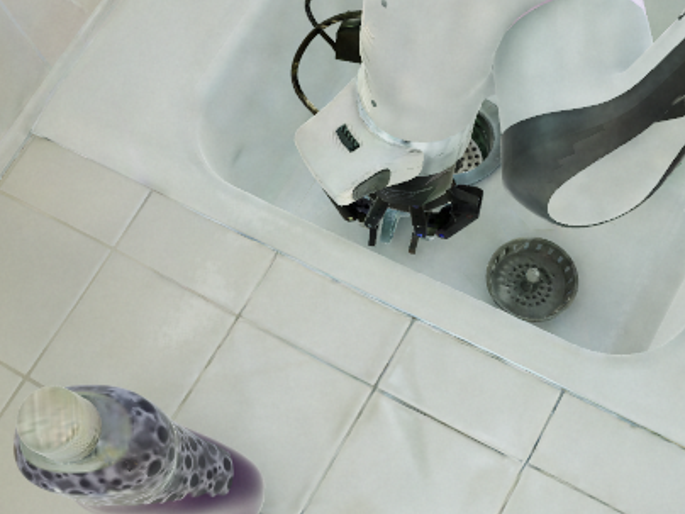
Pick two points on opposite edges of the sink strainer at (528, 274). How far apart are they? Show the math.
Physical size ≈ 8.3 cm
Opposite edges: (500, 246), (564, 311)
Apparent size = √((564 - 500)² + (311 - 246)²) = 91 px
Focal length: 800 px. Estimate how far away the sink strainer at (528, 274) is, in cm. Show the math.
Depth = focal length × physical size / apparent size = 800 × 8.3 / 91 = 73.0 cm
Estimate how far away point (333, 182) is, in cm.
56.1
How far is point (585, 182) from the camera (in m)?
0.451
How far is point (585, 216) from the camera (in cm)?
47.8
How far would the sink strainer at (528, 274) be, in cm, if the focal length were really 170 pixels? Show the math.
Depth = focal length × physical size / apparent size = 170 × 8.3 / 91 = 15.5 cm
